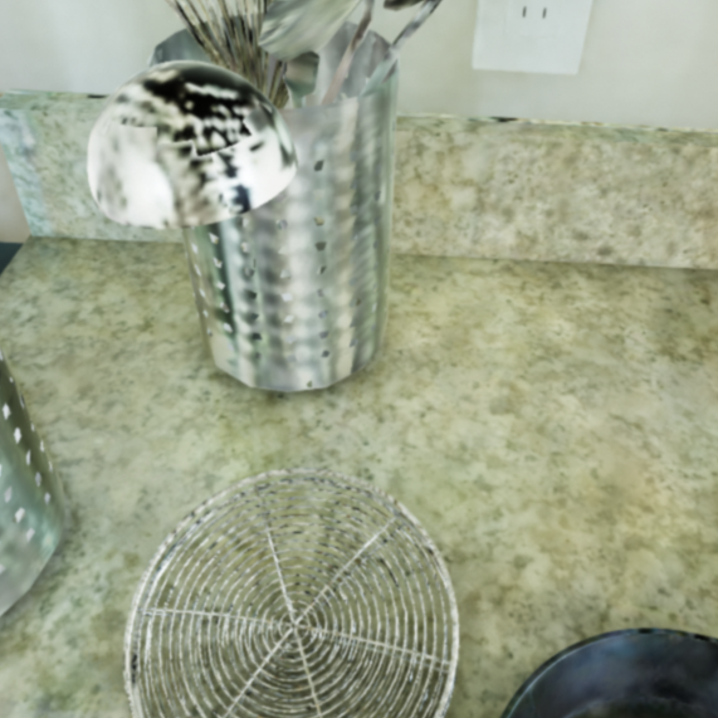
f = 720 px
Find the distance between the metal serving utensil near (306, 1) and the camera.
About 20.0 cm from the camera.
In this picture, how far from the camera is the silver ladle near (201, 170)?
Depth: 19.7 cm.
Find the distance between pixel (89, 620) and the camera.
About 33.3 cm.
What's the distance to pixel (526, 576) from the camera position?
Looks like 34.7 cm.
